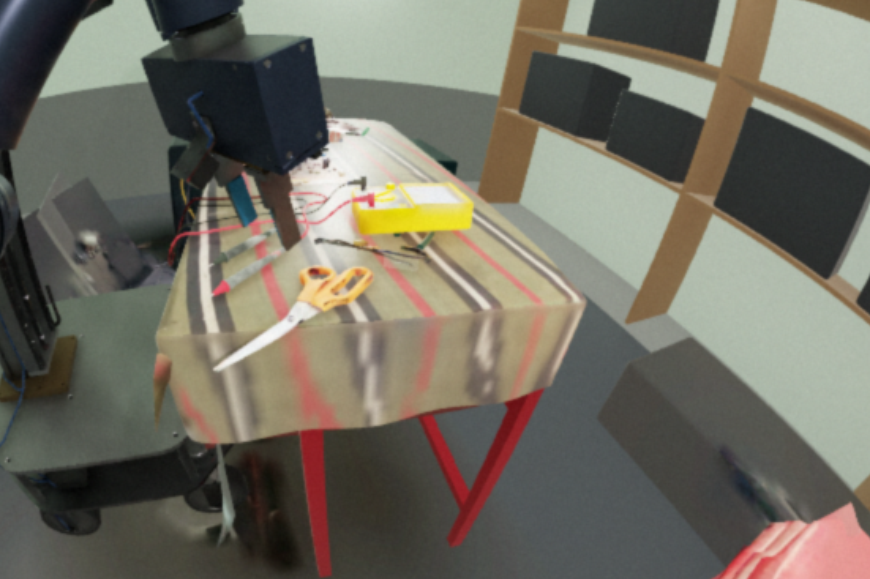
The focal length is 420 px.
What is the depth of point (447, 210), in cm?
55.1
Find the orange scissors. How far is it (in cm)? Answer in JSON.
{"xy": [313, 294], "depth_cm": 40.3}
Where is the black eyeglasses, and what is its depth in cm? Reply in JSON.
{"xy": [327, 248], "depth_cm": 47.8}
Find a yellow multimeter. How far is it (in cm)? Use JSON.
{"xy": [405, 209], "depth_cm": 53.3}
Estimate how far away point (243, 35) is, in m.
0.213
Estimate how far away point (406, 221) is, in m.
0.542
